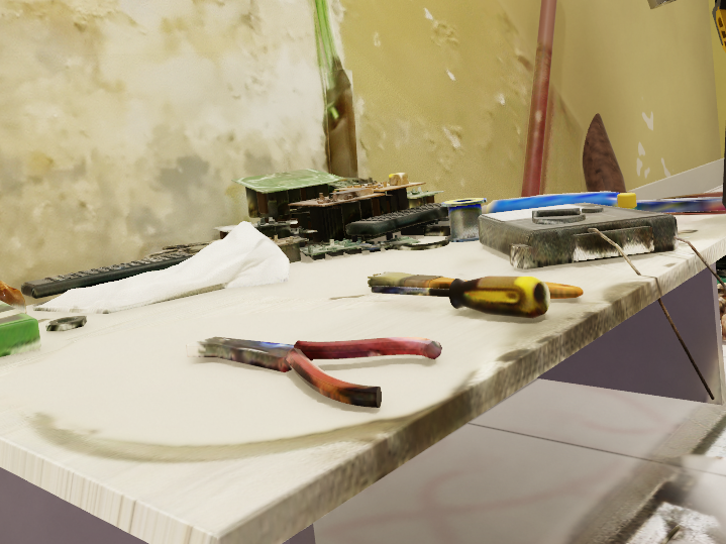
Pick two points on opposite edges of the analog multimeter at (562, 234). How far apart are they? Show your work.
True size ≈ 18.2 cm
Opposite edges: (482, 244), (676, 221)
Size in pixels = √((676 - 482)² + (244 - 221)²) = 195 px
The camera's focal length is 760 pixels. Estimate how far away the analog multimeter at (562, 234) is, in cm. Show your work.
Depth = focal length × true size / size in pixels = 760 × 18.2 / 195 = 70.9 cm
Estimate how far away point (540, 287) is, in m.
0.50
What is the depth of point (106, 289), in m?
0.75
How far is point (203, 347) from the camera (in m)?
0.50
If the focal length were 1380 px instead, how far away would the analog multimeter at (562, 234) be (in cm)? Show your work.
Depth = focal length × true size / size in pixels = 1380 × 18.2 / 195 = 128.8 cm
